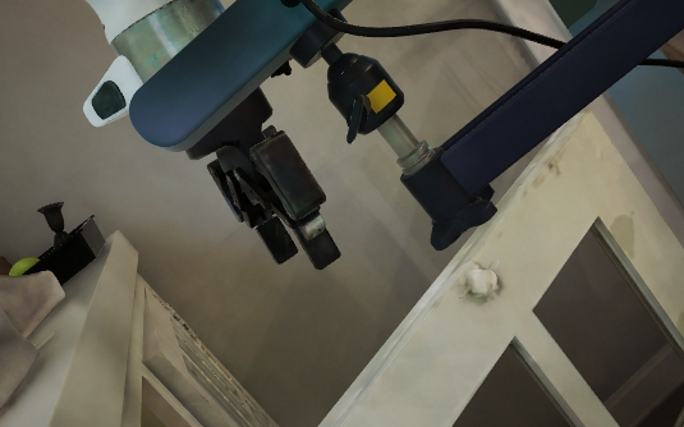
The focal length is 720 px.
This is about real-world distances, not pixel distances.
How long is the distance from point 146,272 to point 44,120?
1.077 feet

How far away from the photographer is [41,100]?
1.27 meters

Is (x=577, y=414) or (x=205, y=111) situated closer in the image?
(x=205, y=111)

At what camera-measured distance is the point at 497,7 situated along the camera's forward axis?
146.8 centimetres

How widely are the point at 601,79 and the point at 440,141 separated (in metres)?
1.16

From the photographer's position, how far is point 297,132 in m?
1.40

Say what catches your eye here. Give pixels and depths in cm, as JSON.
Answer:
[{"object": "dark vessel", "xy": [56, 221], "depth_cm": 111.1}, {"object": "white cabinet panel", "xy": [223, 396], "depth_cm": 104.7}]

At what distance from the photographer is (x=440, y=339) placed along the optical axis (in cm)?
46.5

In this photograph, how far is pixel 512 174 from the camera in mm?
1530

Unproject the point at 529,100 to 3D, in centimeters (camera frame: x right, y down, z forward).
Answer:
(8.5, -5.1, 32.8)

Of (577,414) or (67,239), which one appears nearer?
(577,414)

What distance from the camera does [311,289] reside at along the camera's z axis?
4.717 feet

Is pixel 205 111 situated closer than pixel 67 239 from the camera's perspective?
Yes

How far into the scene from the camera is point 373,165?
144.7cm

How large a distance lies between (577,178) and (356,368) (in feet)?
3.28

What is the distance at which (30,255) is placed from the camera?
4.238ft

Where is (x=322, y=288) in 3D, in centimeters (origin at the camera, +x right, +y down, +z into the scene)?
(-3.8, 15.0, 144.4)

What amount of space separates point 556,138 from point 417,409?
249 millimetres
